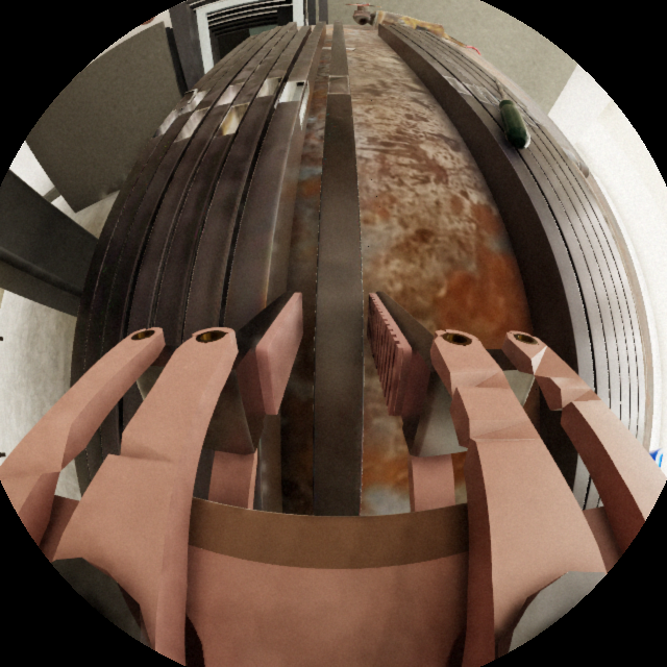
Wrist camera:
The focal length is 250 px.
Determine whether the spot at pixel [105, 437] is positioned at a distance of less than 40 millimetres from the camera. no
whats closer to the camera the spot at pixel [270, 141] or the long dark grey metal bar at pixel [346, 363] the long dark grey metal bar at pixel [346, 363]
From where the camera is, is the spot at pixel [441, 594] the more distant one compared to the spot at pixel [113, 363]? no
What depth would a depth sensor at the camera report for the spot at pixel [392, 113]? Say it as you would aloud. one hundred eighty millimetres
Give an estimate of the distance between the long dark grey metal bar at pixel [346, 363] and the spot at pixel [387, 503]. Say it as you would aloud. ninety-one millimetres
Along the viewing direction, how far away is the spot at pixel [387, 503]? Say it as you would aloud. one hundred fifteen millimetres
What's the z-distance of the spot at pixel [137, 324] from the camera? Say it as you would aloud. ninety-nine millimetres
